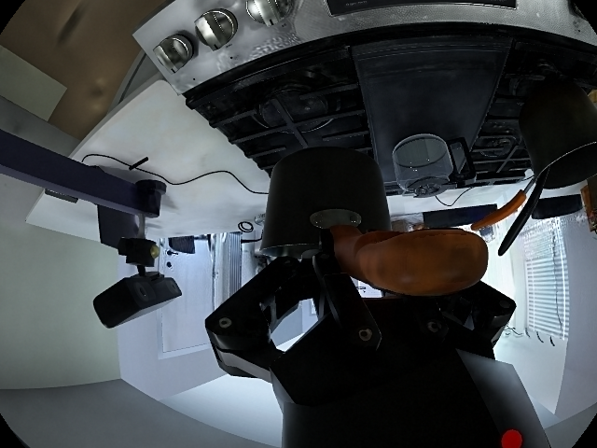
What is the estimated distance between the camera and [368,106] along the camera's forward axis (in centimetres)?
34.7

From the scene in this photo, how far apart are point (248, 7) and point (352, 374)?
0.320m

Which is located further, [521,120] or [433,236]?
[521,120]

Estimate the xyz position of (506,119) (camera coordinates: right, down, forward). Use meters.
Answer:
(0.387, -0.196, 0.307)

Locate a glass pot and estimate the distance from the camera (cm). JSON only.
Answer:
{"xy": [419, 175], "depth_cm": 39.6}

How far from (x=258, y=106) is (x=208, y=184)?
0.351 m

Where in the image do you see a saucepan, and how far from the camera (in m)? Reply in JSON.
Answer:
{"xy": [299, 196], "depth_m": 0.245}

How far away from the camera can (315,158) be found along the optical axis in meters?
0.253

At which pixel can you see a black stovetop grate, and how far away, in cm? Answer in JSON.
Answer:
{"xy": [351, 84], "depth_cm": 29.6}

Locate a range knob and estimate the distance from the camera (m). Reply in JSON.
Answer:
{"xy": [171, 59], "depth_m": 0.228}

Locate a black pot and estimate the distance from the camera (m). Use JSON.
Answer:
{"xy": [541, 118], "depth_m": 0.214}

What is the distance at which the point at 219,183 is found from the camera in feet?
2.215

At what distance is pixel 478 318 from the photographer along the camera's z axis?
79mm

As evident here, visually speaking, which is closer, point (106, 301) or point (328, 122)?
point (106, 301)

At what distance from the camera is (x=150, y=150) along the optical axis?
0.475 m

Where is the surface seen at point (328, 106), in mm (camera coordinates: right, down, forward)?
(55, -211, 402)

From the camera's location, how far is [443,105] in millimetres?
319

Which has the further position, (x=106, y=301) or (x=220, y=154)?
(x=220, y=154)

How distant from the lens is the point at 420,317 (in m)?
0.073

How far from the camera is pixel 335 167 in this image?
247mm

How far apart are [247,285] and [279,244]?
0.141 metres

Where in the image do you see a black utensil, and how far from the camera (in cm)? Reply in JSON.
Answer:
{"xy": [516, 231], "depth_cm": 29.4}

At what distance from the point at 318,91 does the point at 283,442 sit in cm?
36.5
